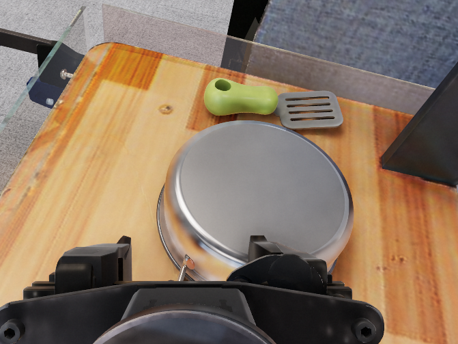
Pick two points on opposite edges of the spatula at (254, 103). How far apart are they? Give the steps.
True size ≈ 9.2 cm
Opposite edges: (204, 97), (341, 114)
Size in the image = √((341 − 204)² + (114 − 97)²) = 138 px
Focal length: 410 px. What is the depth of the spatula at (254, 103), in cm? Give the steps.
Distance from the camera = focal length × true size ÷ size in the image = 410 × 9.2 ÷ 138 = 27.3 cm
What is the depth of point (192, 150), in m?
0.20
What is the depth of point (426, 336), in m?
0.19
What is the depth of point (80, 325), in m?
0.11
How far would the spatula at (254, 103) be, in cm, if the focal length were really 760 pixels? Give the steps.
Distance from the camera = focal length × true size ÷ size in the image = 760 × 9.2 ÷ 138 = 50.7 cm
